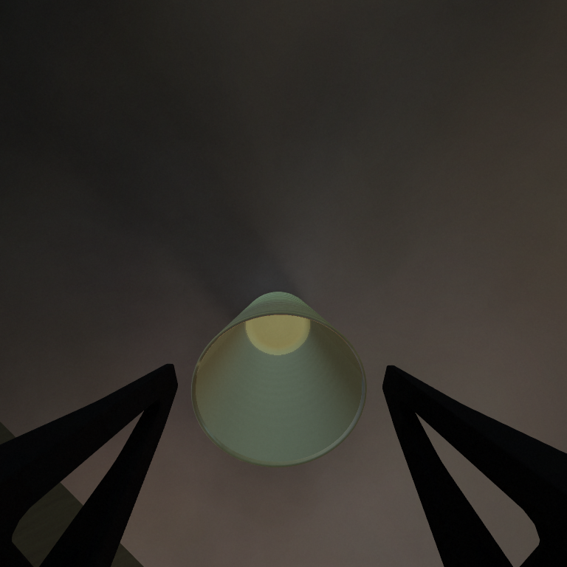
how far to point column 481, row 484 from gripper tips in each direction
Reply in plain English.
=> 0.193 m to the right, 0.183 m down and 0.049 m forward.
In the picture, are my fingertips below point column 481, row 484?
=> No.
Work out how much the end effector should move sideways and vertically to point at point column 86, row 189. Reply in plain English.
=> I'd say 0.133 m to the left and 0.081 m up.
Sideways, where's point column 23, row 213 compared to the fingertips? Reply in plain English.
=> Something like 0.179 m to the left.
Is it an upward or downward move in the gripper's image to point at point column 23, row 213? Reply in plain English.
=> Move up in the image.
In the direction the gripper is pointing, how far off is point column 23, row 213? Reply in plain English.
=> Something like 0.082 m.
